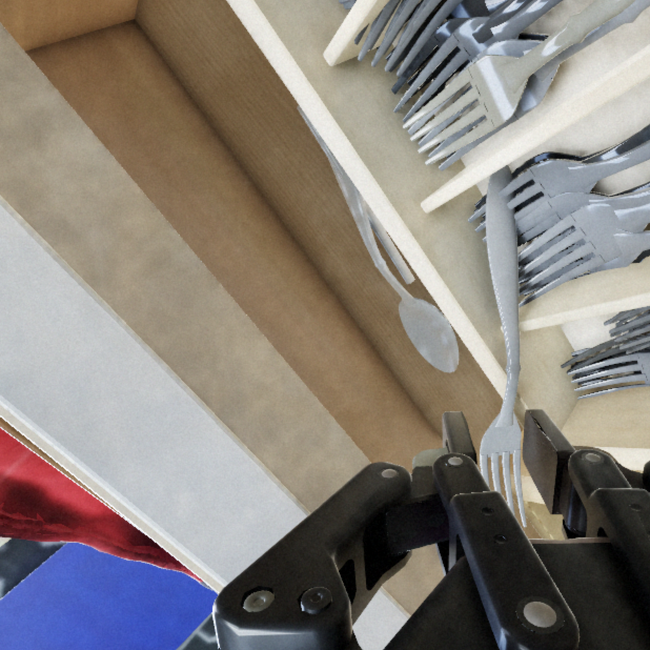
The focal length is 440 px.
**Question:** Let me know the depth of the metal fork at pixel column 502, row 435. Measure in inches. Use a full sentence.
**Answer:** The depth of the metal fork at pixel column 502, row 435 is 7.9 inches.

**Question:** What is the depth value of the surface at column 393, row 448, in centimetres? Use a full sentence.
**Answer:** Seen from the camera, the surface at column 393, row 448 lies at a depth of 39.4 centimetres.

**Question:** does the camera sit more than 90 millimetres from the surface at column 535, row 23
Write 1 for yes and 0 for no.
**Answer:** 1

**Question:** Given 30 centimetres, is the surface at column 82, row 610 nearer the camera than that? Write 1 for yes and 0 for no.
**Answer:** 0

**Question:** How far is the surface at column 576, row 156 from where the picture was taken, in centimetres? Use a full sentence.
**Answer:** The z-distance from the camera to the surface at column 576, row 156 is 16.3 centimetres.

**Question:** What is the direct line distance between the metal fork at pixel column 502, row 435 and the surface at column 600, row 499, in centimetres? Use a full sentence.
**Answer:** The 3D distance between the metal fork at pixel column 502, row 435 and the surface at column 600, row 499 comes to 12.1 centimetres.

